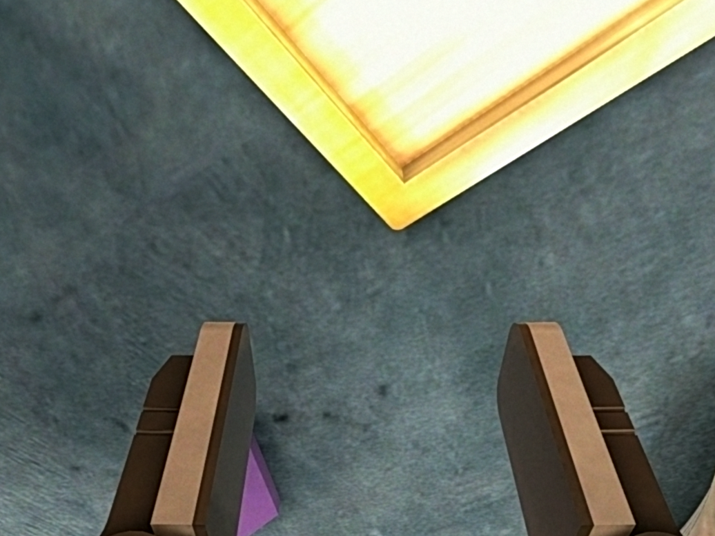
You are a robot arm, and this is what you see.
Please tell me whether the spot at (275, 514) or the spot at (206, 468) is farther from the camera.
spot at (275, 514)
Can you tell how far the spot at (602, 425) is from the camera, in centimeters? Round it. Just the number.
9
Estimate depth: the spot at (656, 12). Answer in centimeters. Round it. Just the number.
11
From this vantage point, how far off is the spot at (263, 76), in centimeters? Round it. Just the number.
12
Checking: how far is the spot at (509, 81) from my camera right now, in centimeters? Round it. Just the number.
12
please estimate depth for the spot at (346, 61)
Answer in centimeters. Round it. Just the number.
12
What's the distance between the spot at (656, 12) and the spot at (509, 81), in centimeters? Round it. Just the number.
3
